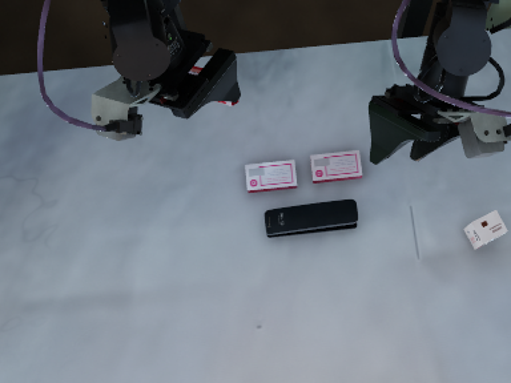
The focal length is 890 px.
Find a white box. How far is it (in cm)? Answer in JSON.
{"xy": [486, 229], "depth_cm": 113.9}
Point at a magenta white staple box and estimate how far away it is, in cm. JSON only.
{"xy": [346, 169], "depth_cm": 119.3}
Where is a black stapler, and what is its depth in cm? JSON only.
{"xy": [310, 216], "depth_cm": 115.0}
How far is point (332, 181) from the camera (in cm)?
120.5
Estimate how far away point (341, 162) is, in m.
1.195
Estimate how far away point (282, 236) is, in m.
1.183
